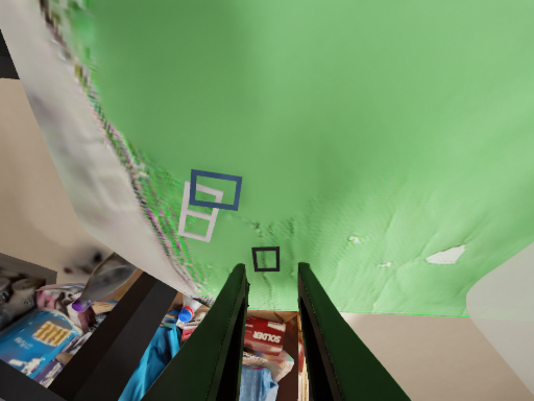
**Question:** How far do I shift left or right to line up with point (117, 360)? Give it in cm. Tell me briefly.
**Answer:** Roughly 16 cm left.

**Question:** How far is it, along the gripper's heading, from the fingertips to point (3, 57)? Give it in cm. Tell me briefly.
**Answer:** Around 16 cm forward.

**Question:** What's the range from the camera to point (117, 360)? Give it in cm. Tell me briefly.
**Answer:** Looks like 20 cm.

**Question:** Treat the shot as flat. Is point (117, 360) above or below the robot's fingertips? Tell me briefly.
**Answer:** Point (117, 360) appears below the robot's fingertips in the shot.

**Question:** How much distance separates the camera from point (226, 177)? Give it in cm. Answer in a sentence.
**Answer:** It's about 7 cm away.

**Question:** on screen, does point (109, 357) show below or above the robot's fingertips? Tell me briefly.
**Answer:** In the image, point (109, 357) is below the robot's fingertips.

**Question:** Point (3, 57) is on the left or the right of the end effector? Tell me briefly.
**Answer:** Left, I think.

